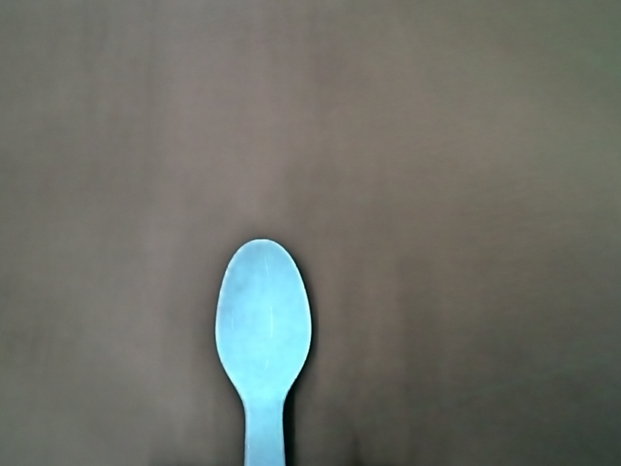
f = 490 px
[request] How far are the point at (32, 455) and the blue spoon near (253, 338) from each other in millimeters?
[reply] 84
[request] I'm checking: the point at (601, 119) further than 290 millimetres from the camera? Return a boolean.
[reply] False
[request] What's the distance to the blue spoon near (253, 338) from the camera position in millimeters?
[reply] 176
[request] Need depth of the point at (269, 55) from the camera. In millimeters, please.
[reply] 212
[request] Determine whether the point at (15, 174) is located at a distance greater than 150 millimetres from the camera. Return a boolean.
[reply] True
